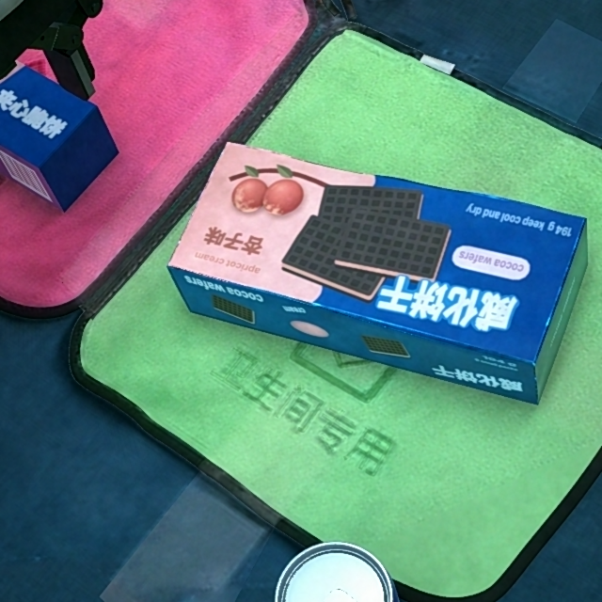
Next, the distance between pixel 388,347 and pixel 471,139. In inches, please. 6.5
Pixel 395,147 is less than 20 inches from camera, true? no
Checking: how far is pixel 390,330 from my camera right now? In inches, please. 25.8
Pixel 471,139 — depth? In inches, please. 30.2
Q: distance between pixel 390,330 and pixel 389,131? In inches, please. 6.8
depth from camera for pixel 465,177
In inches, please. 29.7
Estimate the distance from the camera to pixel 388,347. In inches, please. 26.7
What is the depth value of pixel 389,131? In inches, please. 30.7
